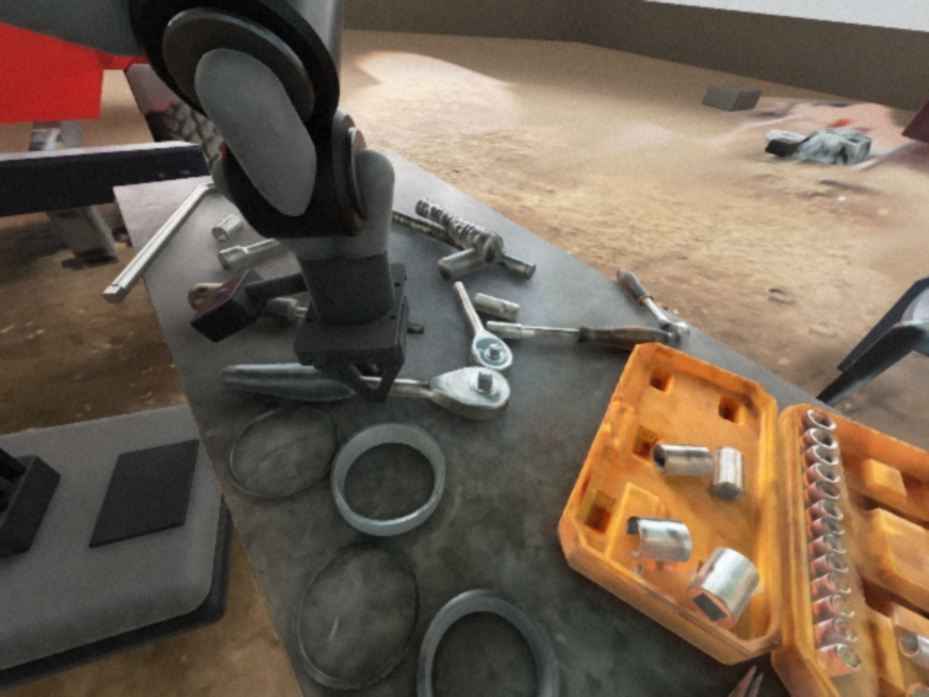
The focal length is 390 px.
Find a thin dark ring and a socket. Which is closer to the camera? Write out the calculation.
Thin dark ring: at (324, 680), depth ~ 20.4 cm
Socket: at (722, 471), depth ~ 28.9 cm
Depths: 20.4 < 28.9
Closer: thin dark ring
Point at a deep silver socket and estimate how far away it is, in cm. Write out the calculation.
Position in the image: (510, 314)
Edges: (474, 300), (518, 312)
Size in the image = sqrt((518 - 474)**2 + (312 - 300)**2) = 46 px
Real size ~ 5.2 cm
Distance = focal length * real size / size in the image = 390 * 5.2 / 46 = 44.1 cm
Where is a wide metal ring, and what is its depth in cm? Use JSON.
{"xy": [386, 529], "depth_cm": 25.4}
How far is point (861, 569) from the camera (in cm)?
26.7
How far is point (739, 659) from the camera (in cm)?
21.2
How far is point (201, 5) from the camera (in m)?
0.115
